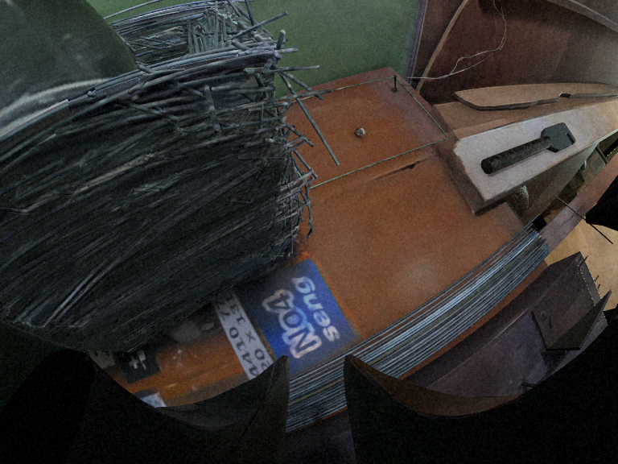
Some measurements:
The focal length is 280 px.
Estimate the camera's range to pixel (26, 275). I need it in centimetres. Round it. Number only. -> 9
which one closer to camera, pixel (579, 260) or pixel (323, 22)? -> pixel (579, 260)
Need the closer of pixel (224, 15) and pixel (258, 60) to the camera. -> pixel (258, 60)
